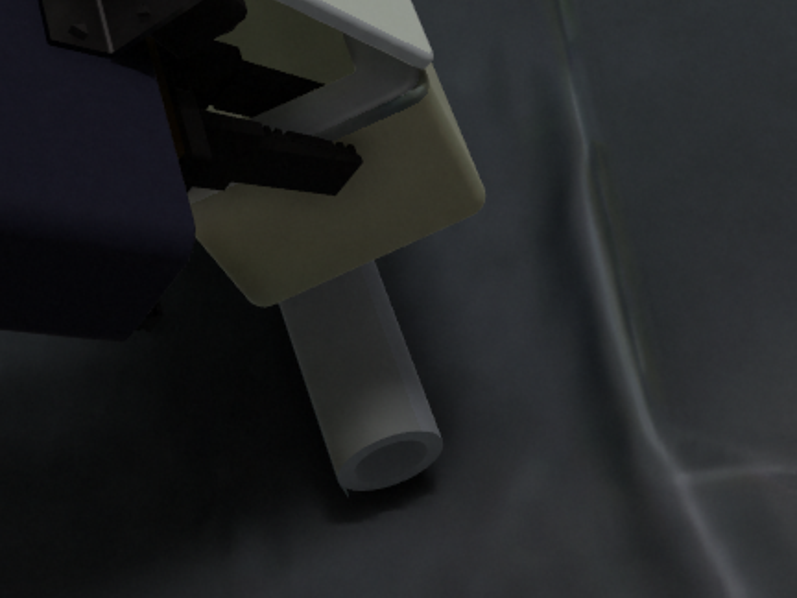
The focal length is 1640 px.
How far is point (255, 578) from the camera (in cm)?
58.2
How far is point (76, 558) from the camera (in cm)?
57.9
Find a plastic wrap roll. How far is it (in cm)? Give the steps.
Position in the image: (362, 386)
Edges: (310, 400), (412, 361)
Size in the image = sqrt((412 - 310)**2 + (400 - 361)**2) = 109 px
Actual size ~ 3.9 cm
Depth = focal length * actual size / size in the image = 1640 * 3.9 / 109 = 58.7 cm
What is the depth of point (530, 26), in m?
0.759
